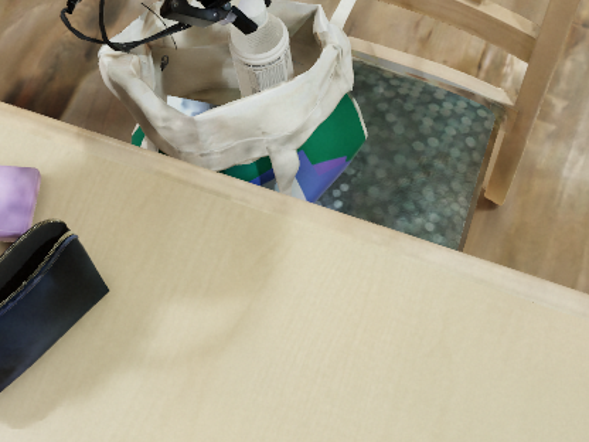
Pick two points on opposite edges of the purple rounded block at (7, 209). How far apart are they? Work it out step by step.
Actual size ≈ 7.9 cm
Edges: (1, 240), (17, 166)
Size in pixels = √((17 - 1)² + (240 - 166)²) = 76 px
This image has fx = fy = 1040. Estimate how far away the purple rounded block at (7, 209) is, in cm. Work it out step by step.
Distance from the camera = focal length × actual size / size in pixels = 1040 × 7.9 / 76 = 108.1 cm
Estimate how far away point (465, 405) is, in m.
0.893
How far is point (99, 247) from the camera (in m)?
1.013
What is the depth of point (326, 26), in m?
1.195
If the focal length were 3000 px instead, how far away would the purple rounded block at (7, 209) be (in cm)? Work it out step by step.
Distance from the camera = focal length × actual size / size in pixels = 3000 × 7.9 / 76 = 311.8 cm
